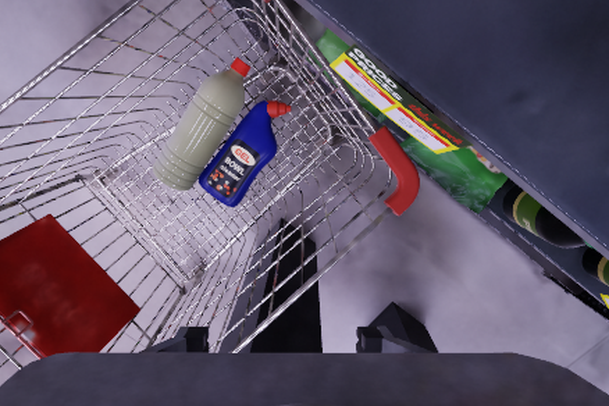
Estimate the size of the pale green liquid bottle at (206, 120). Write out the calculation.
Actual size ≈ 22.4 cm
Opposite edges: (166, 184), (237, 72)
Size in pixels = √((237 − 166)² + (184 − 72)²) = 133 px
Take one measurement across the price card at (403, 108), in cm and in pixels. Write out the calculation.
Actual size ≈ 10.8 cm
Opposite edges: (340, 55), (453, 150)
Size in pixels = √((453 − 340)² + (150 − 55)²) = 148 px
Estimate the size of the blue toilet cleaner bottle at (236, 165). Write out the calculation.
Actual size ≈ 17.2 cm
Opposite edges: (213, 197), (271, 120)
Size in pixels = √((271 − 213)² + (197 − 120)²) = 96 px
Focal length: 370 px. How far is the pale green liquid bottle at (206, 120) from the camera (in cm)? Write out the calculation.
Distance from the camera = focal length × actual size / size in pixels = 370 × 22.4 / 133 = 62.3 cm
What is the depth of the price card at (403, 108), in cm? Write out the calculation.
Distance from the camera = focal length × actual size / size in pixels = 370 × 10.8 / 148 = 27.0 cm
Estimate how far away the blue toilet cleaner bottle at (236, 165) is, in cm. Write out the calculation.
Distance from the camera = focal length × actual size / size in pixels = 370 × 17.2 / 96 = 66.3 cm
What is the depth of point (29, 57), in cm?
112.9
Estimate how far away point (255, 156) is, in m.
0.656
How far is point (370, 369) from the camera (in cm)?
13.4
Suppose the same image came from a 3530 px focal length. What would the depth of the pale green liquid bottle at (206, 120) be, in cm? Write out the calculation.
Distance from the camera = focal length × actual size / size in pixels = 3530 × 22.4 / 133 = 594.5 cm
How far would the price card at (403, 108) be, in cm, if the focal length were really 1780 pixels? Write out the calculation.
Distance from the camera = focal length × actual size / size in pixels = 1780 × 10.8 / 148 = 129.9 cm
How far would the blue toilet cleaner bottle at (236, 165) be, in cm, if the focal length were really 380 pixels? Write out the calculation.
Distance from the camera = focal length × actual size / size in pixels = 380 × 17.2 / 96 = 68.1 cm
